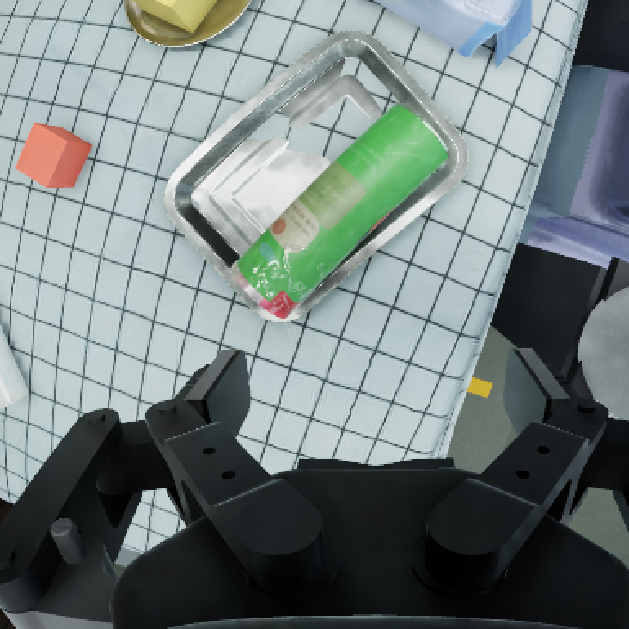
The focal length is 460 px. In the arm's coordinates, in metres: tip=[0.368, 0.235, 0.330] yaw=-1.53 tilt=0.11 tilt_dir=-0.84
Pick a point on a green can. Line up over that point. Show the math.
Green can: pixel (383, 152)
Where the gripper would land: (352, 261)
Gap right in the image ≈ 0.024 m
Gap up in the image ≈ 0.094 m
Image right, in the arm's axes = (cos(yaw), sin(yaw)) = (cos(-1.53), sin(-1.53)) = (0.041, -0.999)
Image up, in the arm's axes = (-sin(yaw), cos(yaw)) = (0.999, 0.041)
Move = gap right × image right + gap up × image up = 0.024 × (0.041, -0.999) + 0.094 × (0.999, 0.041) = (0.095, -0.020) m
Goal = tip + move = (0.368, 0.235) + (0.095, -0.020) = (0.463, 0.215) m
Length of the move = √(0.095² + (-0.020)²) = 0.097 m
Lined up before moving (within 0.02 m)? 0.097 ≥ 0.02, so no
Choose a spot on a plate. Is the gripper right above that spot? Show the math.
Plate: pixel (138, 18)
Where the gripper would land: (352, 261)
Gap right in the image ≈ -0.212 m
Gap up in the image ≈ 0.259 m
Image right, in the arm's axes = (cos(yaw), sin(yaw)) = (cos(-1.53), sin(-1.53)) = (0.041, -0.999)
Image up, in the arm's axes = (-sin(yaw), cos(yaw)) = (0.999, 0.041)
Move = gap right × image right + gap up × image up = -0.212 × (0.041, -0.999) + 0.259 × (0.999, 0.041) = (0.250, 0.222) m
Goal = tip + move = (0.368, 0.235) + (0.250, 0.222) = (0.618, 0.457) m
Length of the move = √(0.250² + 0.222²) = 0.334 m
Lined up (within 0.02 m)? 0.334 ≥ 0.02, so no
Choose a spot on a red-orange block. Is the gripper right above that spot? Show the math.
Red-orange block: pixel (54, 165)
Where the gripper would land: (352, 261)
Gap right in the image ≈ -0.278 m
Gap up in the image ≈ 0.111 m
Image right, in the arm's axes = (cos(yaw), sin(yaw)) = (cos(-1.53), sin(-1.53)) = (0.041, -0.999)
Image up, in the arm's axes = (-sin(yaw), cos(yaw)) = (0.999, 0.041)
Move = gap right × image right + gap up × image up = -0.278 × (0.041, -0.999) + 0.111 × (0.999, 0.041) = (0.099, 0.282) m
Goal = tip + move = (0.368, 0.235) + (0.099, 0.282) = (0.467, 0.517) m
Length of the move = √(0.099² + 0.282²) = 0.299 m
Lined up (within 0.02 m)? 0.299 ≥ 0.02, so no
